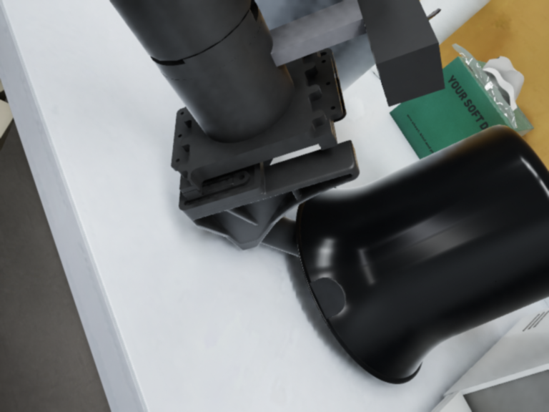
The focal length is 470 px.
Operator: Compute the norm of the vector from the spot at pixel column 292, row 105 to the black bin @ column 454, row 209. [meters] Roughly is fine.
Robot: About 0.14 m
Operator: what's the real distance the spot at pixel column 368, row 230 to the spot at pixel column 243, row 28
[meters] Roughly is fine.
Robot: About 0.18 m
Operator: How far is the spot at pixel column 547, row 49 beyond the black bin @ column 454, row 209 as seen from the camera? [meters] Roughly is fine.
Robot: About 0.33 m
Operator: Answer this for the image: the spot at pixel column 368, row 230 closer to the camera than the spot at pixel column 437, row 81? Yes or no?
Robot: No
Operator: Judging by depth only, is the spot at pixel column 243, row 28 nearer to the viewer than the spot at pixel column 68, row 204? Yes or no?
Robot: Yes
